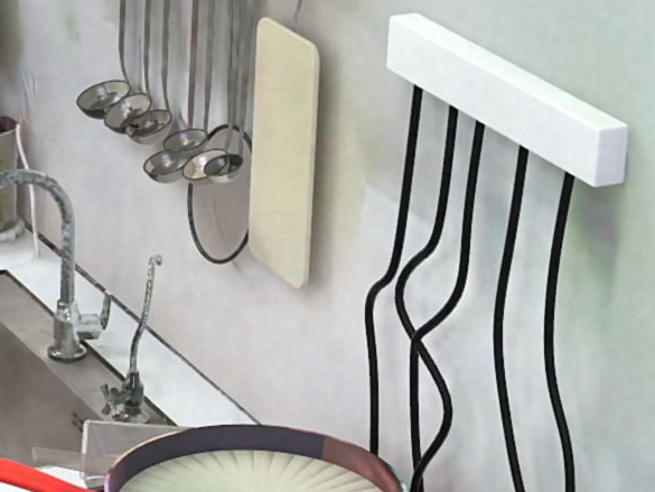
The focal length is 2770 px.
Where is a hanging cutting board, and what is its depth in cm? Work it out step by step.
Position in the image: (278, 152)
Edges: (278, 274), (289, 29)
Span in the image = sqrt((289 - 278)**2 + (274 - 29)**2) = 245 px
True span ~ 29.9 cm
Depth = focal length * true span / span in the image = 2770 * 29.9 / 245 = 338.1 cm
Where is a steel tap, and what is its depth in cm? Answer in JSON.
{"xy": [71, 317], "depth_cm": 362.4}
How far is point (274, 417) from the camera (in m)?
3.43
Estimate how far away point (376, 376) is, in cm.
313.0
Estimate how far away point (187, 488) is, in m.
3.02
